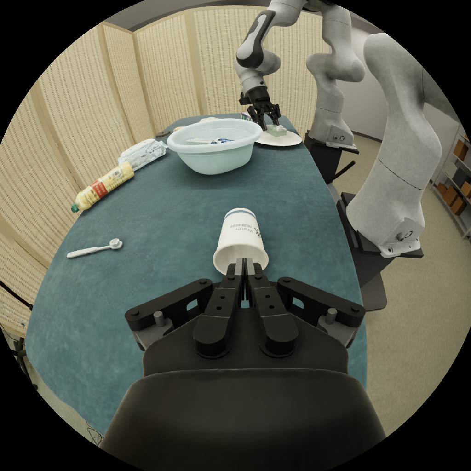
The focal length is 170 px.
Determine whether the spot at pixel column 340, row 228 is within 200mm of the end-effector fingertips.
No.

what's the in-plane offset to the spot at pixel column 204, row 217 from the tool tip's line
Left by 75mm, then up by 21mm.

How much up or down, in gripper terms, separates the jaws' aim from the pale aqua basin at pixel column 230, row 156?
Up by 156mm.

